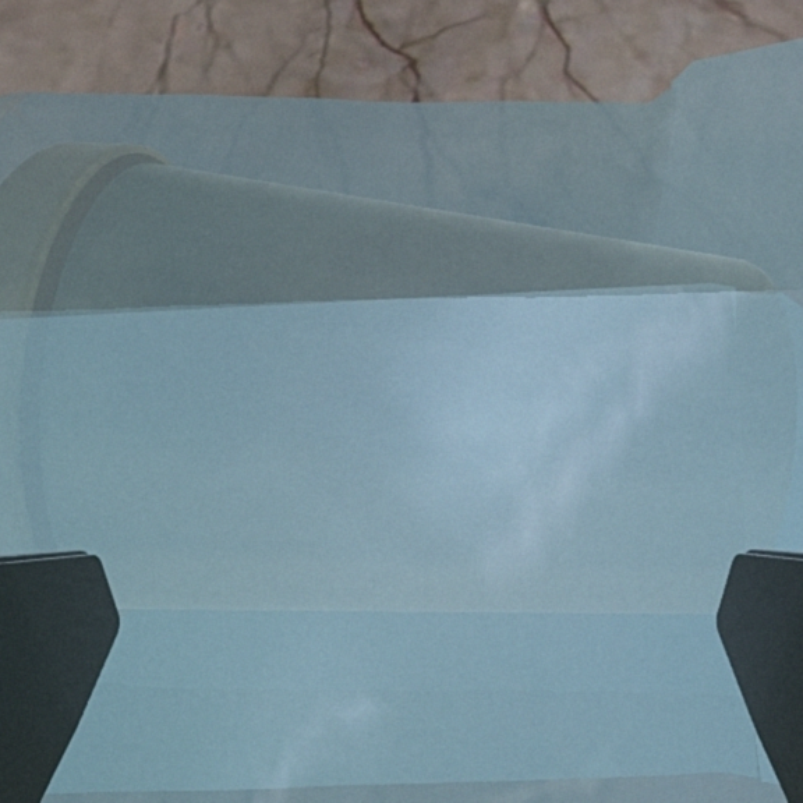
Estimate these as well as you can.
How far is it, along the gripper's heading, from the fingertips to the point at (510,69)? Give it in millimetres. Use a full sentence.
The forward distance from the fingertips along the tool axis to the point at (510,69) is 207 millimetres.

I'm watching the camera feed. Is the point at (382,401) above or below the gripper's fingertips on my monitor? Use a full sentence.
In the shot, the point at (382,401) is above the gripper's fingertips.

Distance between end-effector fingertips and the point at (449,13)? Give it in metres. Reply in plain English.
Straight-line range from the fingertips to the point at (449,13): 0.234 metres.

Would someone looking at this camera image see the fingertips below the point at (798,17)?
Yes.

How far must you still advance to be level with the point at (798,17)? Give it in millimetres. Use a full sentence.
The approach-axis offset between the TCP and the point at (798,17) is 213 millimetres.

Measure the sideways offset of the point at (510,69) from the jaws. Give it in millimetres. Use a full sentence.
For the fingers to line up with the point at (510,69), the hand should shift 26 millimetres to the right.

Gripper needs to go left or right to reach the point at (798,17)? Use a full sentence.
With the gripper as reference, the point at (798,17) sits to the right.

